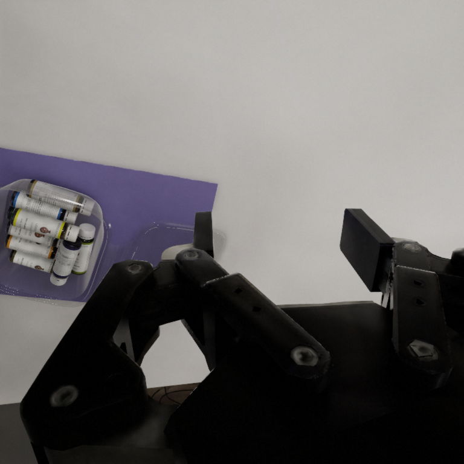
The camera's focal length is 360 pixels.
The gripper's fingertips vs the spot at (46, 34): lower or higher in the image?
Lower

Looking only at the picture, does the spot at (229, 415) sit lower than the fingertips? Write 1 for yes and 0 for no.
1

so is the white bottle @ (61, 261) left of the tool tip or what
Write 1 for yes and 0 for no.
1

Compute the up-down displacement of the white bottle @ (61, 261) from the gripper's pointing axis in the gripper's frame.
Down by 17.5 cm

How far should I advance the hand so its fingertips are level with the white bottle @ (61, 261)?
28.3 cm

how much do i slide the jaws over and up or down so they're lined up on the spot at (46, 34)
Left by 19.3 cm, up by 9.6 cm

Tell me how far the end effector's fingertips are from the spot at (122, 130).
32.9 cm

